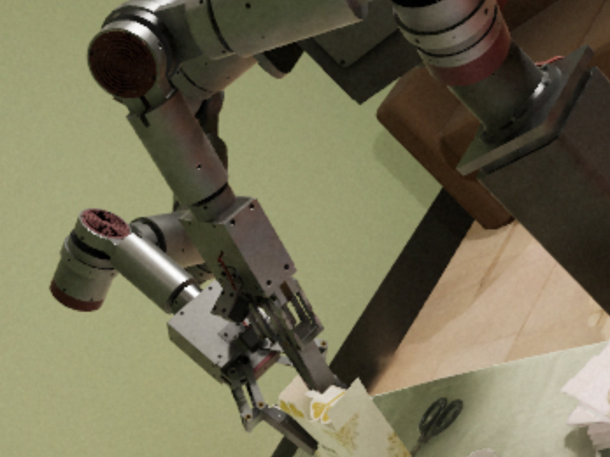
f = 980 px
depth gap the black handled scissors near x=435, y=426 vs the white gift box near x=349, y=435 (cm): 25.3
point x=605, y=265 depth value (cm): 131.1
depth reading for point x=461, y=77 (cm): 81.7
